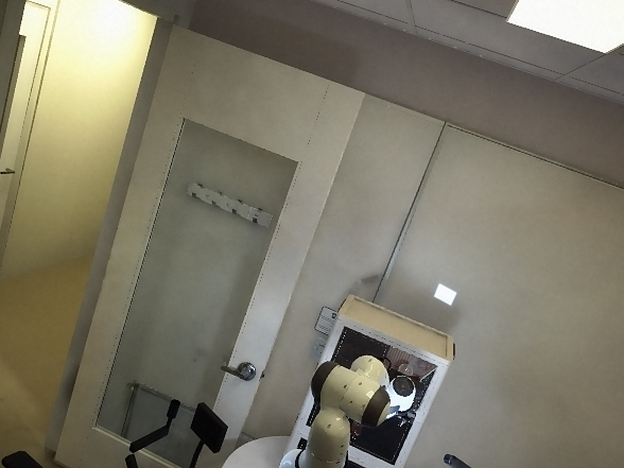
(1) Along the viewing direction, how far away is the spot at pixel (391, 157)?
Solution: About 2.54 m.
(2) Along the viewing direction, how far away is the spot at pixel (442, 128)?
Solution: About 2.47 m.
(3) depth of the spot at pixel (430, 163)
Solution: About 2.50 m.
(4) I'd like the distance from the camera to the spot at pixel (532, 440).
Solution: About 2.58 m.
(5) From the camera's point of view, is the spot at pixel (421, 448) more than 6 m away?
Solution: No.
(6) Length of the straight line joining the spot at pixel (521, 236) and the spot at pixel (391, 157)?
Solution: About 0.66 m.
